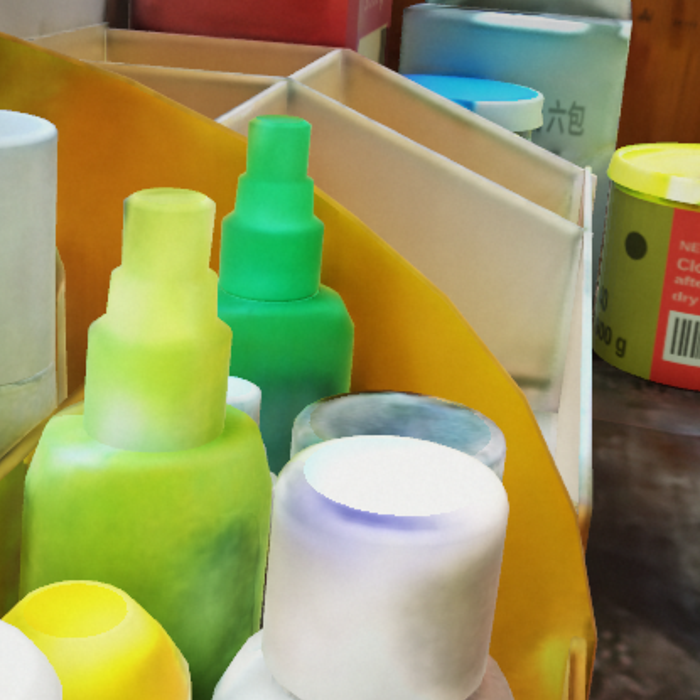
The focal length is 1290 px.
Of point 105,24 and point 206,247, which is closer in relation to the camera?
point 206,247

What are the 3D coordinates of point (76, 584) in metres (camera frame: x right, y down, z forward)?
(-0.040, 0.034, 0.188)

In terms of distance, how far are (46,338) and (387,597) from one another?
3.99 inches

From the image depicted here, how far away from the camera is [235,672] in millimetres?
203

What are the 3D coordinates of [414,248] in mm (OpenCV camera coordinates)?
(31, -49, 627)

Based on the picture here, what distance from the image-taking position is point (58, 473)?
206 millimetres

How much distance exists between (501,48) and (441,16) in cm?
4.5

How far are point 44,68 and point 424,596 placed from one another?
190 mm

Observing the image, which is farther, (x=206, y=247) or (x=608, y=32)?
(x=608, y=32)

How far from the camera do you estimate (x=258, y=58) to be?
0.763m

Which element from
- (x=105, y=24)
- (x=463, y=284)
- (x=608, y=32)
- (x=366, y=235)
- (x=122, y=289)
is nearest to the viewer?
(x=122, y=289)

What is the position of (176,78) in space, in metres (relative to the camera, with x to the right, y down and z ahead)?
(-0.084, -0.131, 0.621)

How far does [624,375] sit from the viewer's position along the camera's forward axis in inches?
31.32

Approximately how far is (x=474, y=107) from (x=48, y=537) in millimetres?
590

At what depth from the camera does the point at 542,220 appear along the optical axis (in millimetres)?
612

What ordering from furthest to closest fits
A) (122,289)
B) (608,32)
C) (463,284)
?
1. (608,32)
2. (463,284)
3. (122,289)

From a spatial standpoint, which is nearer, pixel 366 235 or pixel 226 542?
pixel 226 542

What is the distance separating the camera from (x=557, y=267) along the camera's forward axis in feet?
2.028

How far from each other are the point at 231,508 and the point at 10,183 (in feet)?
0.240

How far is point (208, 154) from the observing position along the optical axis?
31.3 centimetres

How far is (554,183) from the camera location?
0.756 meters

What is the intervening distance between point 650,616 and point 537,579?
8.27 inches

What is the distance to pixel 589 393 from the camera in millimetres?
403
